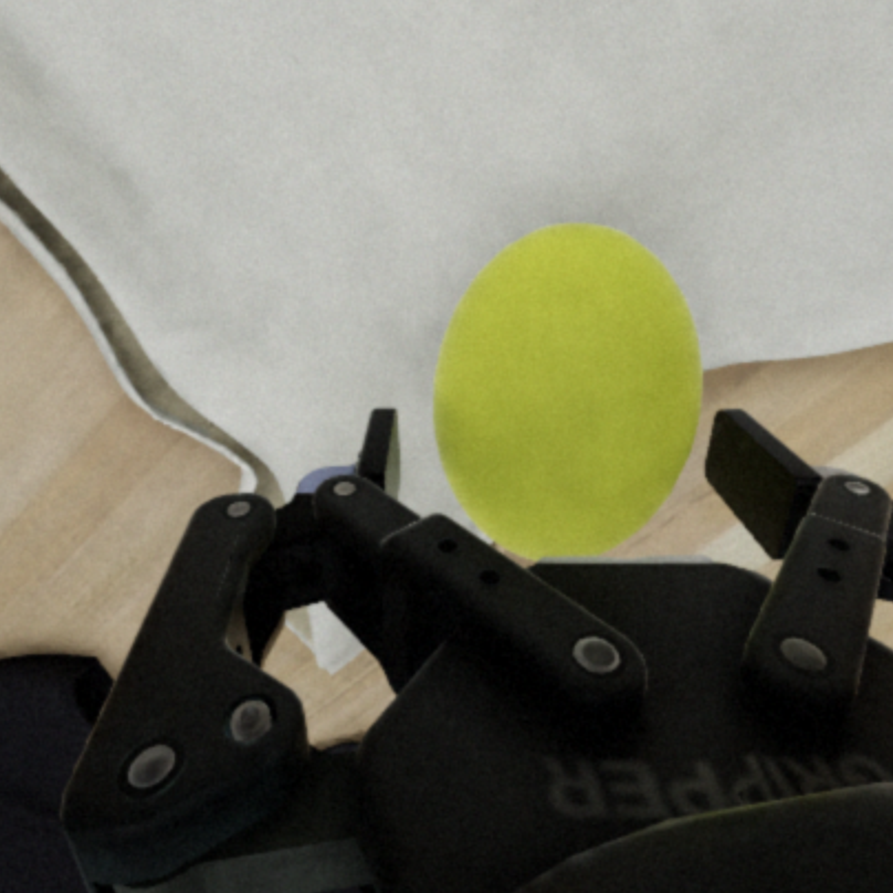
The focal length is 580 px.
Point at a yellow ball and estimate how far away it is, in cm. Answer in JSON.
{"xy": [604, 319], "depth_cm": 11.9}
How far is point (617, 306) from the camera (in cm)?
12.0
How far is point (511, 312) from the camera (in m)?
0.125
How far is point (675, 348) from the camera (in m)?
0.126
